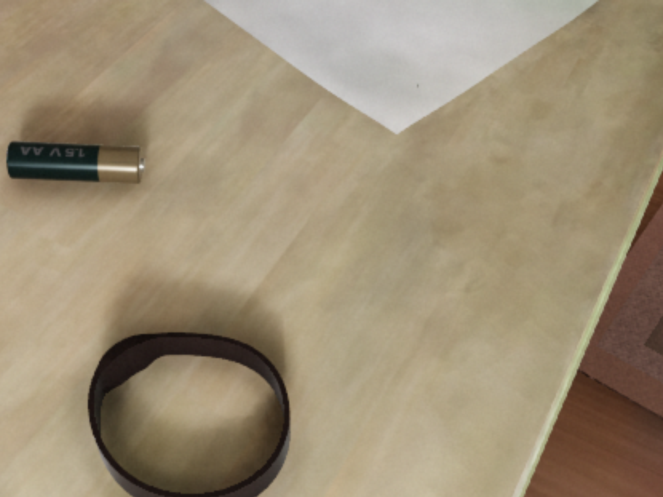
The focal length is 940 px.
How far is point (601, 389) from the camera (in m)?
1.438
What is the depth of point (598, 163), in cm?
38.5
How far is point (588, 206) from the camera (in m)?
0.369
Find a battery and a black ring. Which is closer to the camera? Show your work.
Battery: pixel (79, 170), depth ≈ 34.8 cm
Black ring: pixel (131, 358), depth ≈ 29.7 cm
Comparison: 29.7 < 34.8
Answer: black ring
